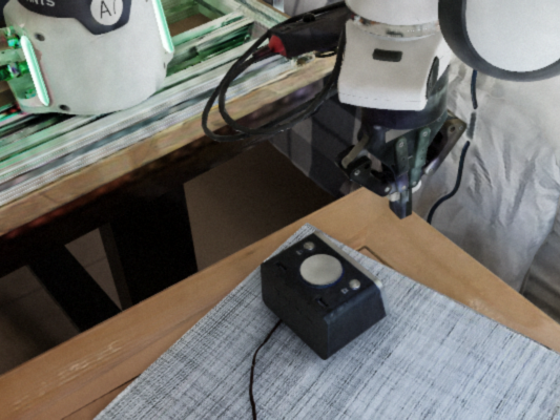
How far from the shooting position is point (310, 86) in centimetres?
92.3

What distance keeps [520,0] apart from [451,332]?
390 mm

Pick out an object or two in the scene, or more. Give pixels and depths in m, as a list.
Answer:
- black box (333,302): 0.648 m

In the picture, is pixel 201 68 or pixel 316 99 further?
pixel 201 68

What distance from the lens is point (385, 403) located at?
0.644m

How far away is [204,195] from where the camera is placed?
6.042 ft

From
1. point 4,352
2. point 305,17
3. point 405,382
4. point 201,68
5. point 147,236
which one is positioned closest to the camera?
point 305,17

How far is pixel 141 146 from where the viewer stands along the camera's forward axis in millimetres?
787

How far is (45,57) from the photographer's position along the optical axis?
28.68 inches

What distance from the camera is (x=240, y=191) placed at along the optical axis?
1.848 metres

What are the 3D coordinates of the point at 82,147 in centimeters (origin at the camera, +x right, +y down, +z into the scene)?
(-20.0, -6.3, 74.0)

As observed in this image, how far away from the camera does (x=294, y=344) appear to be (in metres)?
0.696

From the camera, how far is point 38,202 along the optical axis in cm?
73.8

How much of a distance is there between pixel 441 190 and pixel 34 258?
0.576 meters

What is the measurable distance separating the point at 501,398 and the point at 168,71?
517 millimetres

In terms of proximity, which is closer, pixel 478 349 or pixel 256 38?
pixel 478 349

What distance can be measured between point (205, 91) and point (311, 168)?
56.5cm

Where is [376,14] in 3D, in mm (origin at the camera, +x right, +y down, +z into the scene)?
(69, -140, 515)
